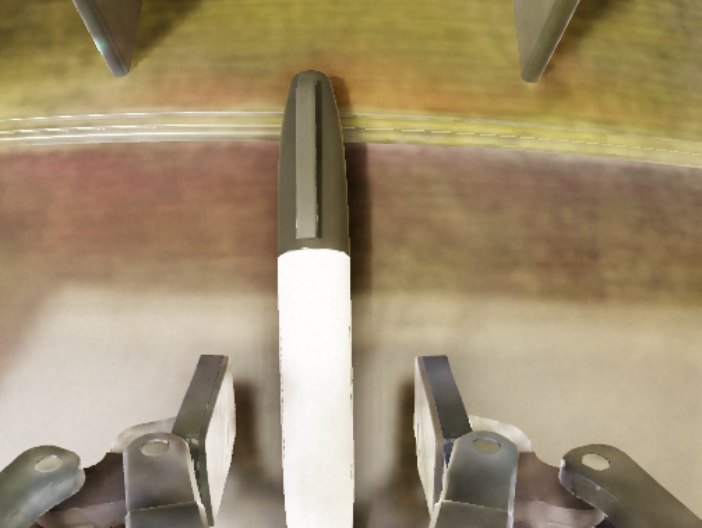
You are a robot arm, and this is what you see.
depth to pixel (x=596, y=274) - 19 cm.
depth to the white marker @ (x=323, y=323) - 17 cm.
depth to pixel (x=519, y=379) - 18 cm.
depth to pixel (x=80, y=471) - 11 cm.
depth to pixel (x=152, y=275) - 19 cm.
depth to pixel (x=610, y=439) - 18 cm.
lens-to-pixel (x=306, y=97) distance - 18 cm.
